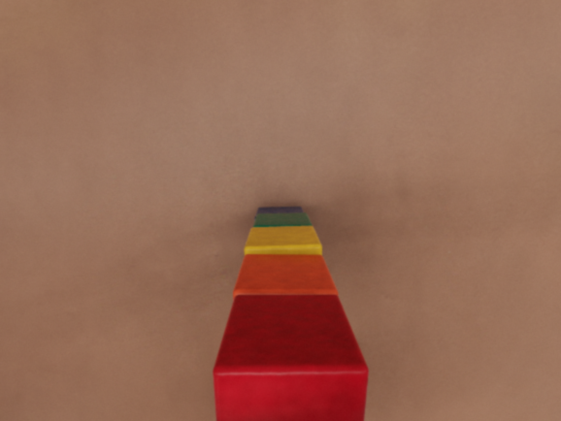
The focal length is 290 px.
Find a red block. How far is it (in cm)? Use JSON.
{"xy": [289, 372], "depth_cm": 8.9}
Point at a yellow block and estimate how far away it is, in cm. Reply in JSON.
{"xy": [268, 243], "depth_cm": 19.2}
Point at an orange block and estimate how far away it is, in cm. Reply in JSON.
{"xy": [305, 272], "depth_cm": 15.8}
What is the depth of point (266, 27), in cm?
29.0
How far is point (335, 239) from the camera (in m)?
0.347
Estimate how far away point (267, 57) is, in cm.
29.7
